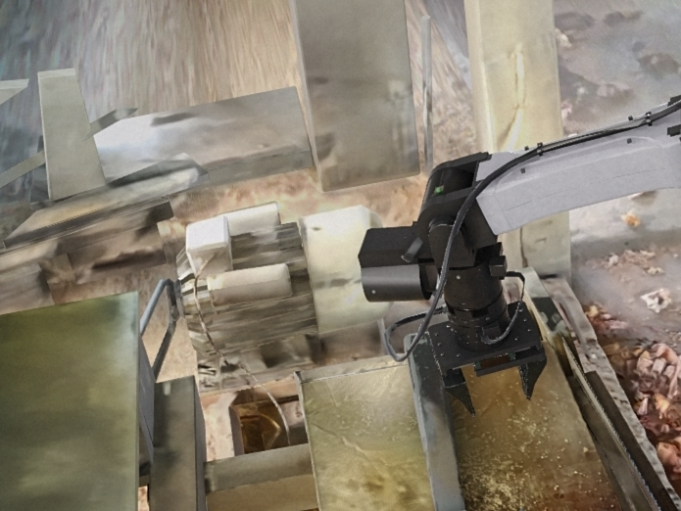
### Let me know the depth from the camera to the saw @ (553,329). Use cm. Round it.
It's about 139 cm away.

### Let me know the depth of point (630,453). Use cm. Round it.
It's about 124 cm away.

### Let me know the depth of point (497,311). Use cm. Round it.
It's about 113 cm away.

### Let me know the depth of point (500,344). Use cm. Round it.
It's about 115 cm away.

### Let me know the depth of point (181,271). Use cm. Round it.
It's about 242 cm away.

